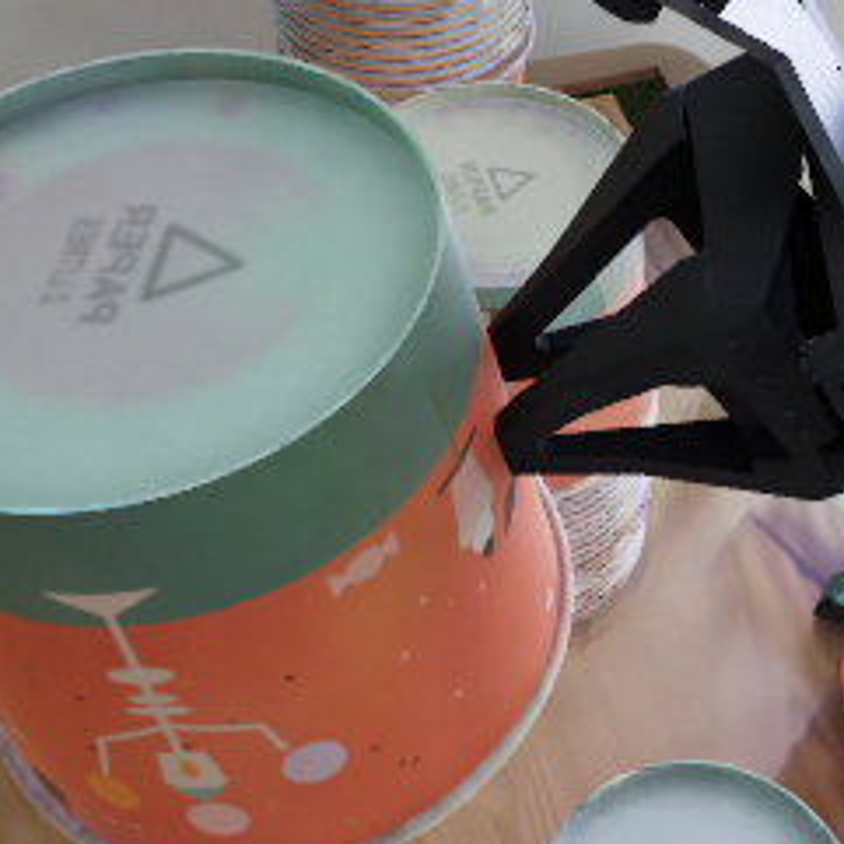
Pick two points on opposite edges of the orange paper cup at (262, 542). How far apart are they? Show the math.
Actual size: about 19.9 cm
Opposite edges: (13, 88), (421, 833)
Apparent size = sqrt((421 - 13)^2 + (833 - 88)^2) = 849 px
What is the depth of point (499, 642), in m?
0.324
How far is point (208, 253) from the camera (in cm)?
27.5
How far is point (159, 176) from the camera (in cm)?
29.0
